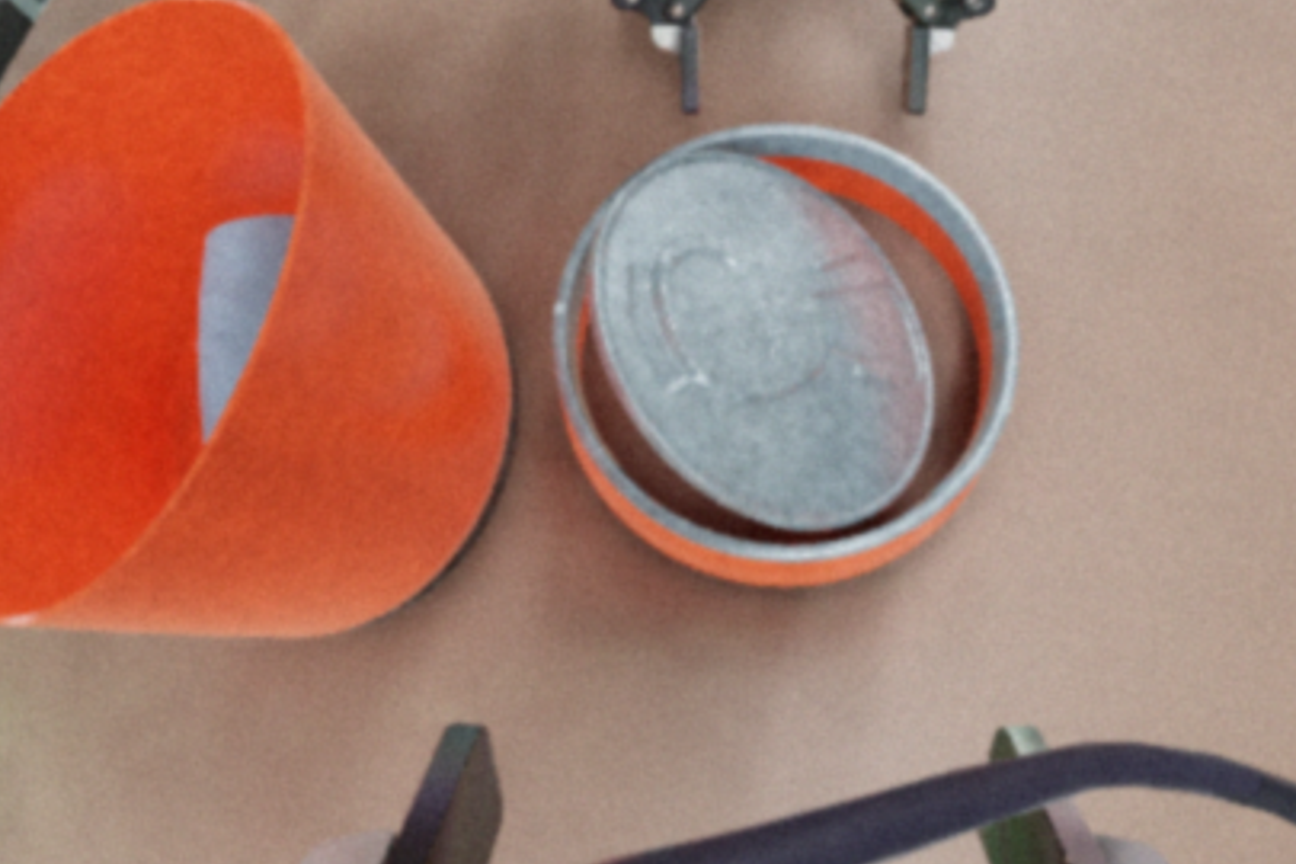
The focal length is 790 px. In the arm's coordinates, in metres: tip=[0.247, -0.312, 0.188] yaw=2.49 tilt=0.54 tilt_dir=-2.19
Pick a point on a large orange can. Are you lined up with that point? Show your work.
Large orange can: pixel (14, 331)
Going straight down, the gripper lands at: (739, 667)
Error right in the image ≈ -0.265 m
Error up in the image ≈ 0.111 m
Image right, in the arm's axes = (cos(yaw), sin(yaw)) = (cos(2.49), sin(2.49)) = (-0.795, 0.606)
Image up, in the arm's axes = (-sin(yaw), cos(yaw)) = (-0.606, -0.795)
Move = error right · image right + error up · image up = -0.265 · (-0.795, 0.606) + 0.111 · (-0.606, -0.795) = (0.143, -0.249) m
Target = tip + move = (0.247, -0.312) + (0.143, -0.249) = (0.390, -0.561) m
Distance to move = √(0.143² + (-0.249)²) = 0.287 m
Lined up (within 0.02 m)? 0.287 ≥ 0.02, so no
